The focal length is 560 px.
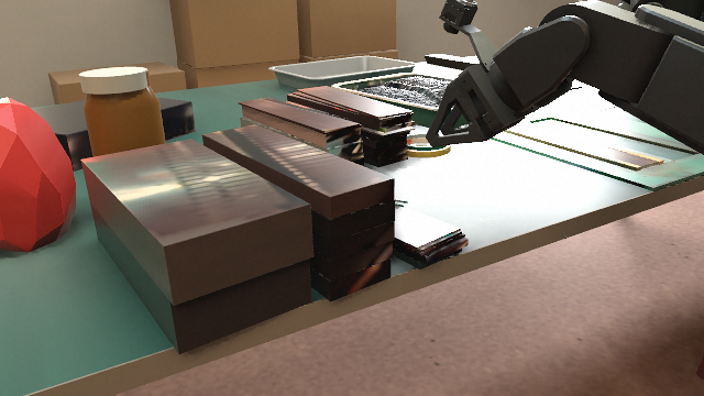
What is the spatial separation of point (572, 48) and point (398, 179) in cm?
38.2

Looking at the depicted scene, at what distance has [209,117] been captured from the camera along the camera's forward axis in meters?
1.220

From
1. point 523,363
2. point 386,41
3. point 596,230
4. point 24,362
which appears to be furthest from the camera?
point 386,41

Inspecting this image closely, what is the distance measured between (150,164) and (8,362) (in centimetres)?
22.5

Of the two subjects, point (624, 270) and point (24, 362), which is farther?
point (624, 270)

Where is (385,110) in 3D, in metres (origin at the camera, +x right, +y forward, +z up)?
(0.051, 0.852, 0.134)

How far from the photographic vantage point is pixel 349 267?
51.2 centimetres

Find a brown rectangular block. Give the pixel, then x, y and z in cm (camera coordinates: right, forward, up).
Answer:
[252, 113], at (-17.3, 96.9, 14.6)

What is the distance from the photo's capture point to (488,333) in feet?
5.687

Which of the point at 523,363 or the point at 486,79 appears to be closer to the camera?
the point at 486,79

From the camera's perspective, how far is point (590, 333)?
1.720 metres

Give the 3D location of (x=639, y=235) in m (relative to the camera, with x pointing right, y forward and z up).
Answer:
(1.209, 2.343, -0.160)

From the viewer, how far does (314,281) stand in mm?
528

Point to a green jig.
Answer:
[657,174]

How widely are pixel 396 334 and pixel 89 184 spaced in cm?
129.7

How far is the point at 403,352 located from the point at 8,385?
1346mm

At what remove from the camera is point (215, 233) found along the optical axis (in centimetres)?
42.2

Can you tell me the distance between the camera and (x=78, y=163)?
89.2 cm

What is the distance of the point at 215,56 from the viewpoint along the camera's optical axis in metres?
2.492
